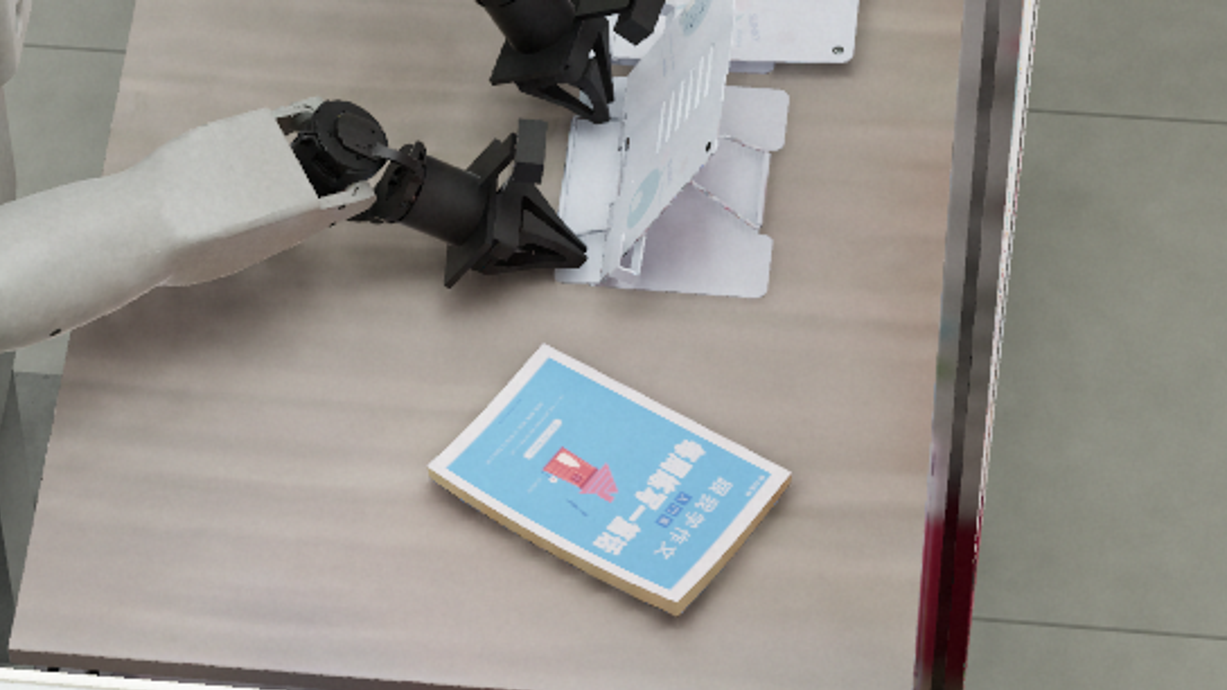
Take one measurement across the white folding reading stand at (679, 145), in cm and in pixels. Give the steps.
Real size ≈ 15.8 cm
Opposite edges: (569, 133), (769, 155)
Size in pixels = sqrt((769 - 569)^2 + (155 - 133)^2) = 201 px
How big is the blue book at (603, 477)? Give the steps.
Real size ≈ 22.9 cm
Opposite edges: (480, 413), (739, 549)
Size in pixels = sqrt((739 - 480)^2 + (549 - 413)^2) = 293 px
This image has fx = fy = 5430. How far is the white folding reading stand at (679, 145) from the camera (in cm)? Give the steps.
Distance from the camera = focal length * real size / size in pixels = 5430 * 15.8 / 201 = 426.8 cm
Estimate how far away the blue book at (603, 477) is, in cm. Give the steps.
Distance from the camera = focal length * real size / size in pixels = 5430 * 22.9 / 293 = 424.4 cm
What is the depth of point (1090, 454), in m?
4.984
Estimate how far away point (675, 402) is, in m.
4.121
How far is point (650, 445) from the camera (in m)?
4.078
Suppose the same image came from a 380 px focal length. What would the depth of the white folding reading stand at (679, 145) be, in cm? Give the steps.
Distance from the camera = focal length * real size / size in pixels = 380 * 15.8 / 201 = 29.9 cm
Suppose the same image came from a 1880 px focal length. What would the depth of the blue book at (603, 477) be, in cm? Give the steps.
Distance from the camera = focal length * real size / size in pixels = 1880 * 22.9 / 293 = 146.9 cm
